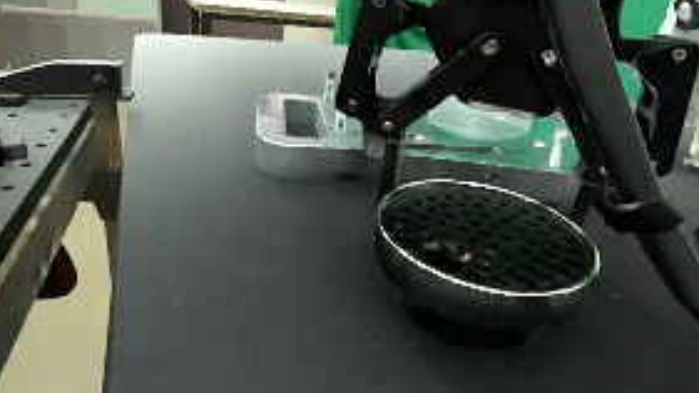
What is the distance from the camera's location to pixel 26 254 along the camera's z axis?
225mm

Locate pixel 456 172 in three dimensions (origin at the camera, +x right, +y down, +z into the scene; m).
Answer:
(0.072, -0.016, 0.299)

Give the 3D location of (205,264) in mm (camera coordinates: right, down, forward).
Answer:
(-62, 29, 212)

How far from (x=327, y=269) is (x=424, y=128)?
175mm

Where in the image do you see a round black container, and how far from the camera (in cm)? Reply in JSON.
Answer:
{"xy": [439, 299], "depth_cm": 15.9}

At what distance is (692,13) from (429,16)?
10.70 inches

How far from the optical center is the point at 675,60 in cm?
17.3

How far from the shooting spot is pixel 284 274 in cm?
21.0

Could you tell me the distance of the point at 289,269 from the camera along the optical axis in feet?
0.702

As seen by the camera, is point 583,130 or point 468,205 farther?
point 468,205

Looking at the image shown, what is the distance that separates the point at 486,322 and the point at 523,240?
47 millimetres

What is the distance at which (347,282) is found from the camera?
0.687ft

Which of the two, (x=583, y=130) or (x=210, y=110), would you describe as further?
(x=210, y=110)

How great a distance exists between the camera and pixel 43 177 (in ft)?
0.869

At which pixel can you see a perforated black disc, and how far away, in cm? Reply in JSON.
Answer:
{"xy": [468, 257], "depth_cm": 17.1}

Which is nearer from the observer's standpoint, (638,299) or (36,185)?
(638,299)

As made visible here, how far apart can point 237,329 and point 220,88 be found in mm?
358

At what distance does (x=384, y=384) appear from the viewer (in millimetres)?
161

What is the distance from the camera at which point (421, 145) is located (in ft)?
1.040
